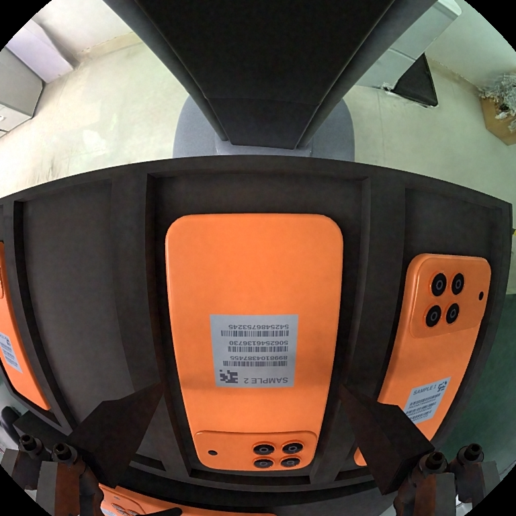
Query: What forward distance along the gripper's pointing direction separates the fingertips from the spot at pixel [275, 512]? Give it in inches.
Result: about 0.3 in
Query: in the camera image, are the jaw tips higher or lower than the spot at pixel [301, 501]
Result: higher
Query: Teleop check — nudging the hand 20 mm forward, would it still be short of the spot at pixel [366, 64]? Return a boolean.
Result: true
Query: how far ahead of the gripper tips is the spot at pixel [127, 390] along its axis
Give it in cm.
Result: about 1.0 cm
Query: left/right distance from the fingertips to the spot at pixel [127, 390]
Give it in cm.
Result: 7.9 cm to the left
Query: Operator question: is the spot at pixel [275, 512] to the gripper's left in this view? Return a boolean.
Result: false
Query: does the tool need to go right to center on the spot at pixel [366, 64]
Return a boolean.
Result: true
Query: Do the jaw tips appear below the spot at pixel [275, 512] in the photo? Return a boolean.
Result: false
